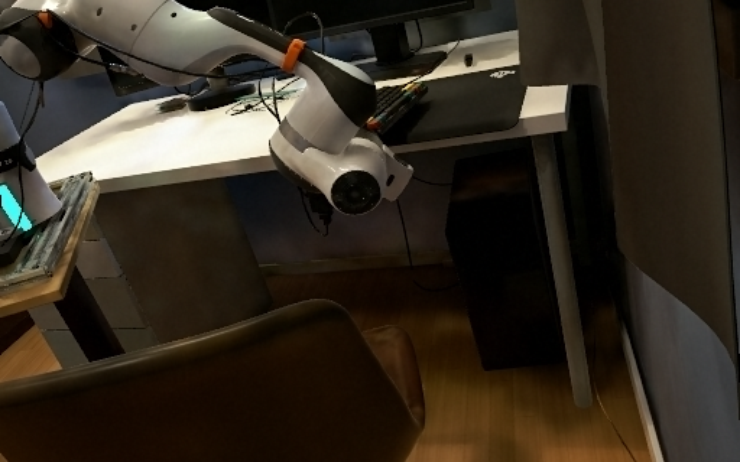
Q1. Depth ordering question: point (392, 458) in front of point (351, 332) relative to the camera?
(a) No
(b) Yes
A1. (a)

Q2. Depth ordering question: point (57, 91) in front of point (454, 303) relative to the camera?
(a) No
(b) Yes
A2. (a)

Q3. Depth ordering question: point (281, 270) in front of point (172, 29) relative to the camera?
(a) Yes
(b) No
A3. (b)

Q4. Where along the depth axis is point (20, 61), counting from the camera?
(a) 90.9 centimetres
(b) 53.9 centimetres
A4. (a)

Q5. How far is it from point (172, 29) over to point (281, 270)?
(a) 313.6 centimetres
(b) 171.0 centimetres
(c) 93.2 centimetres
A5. (b)

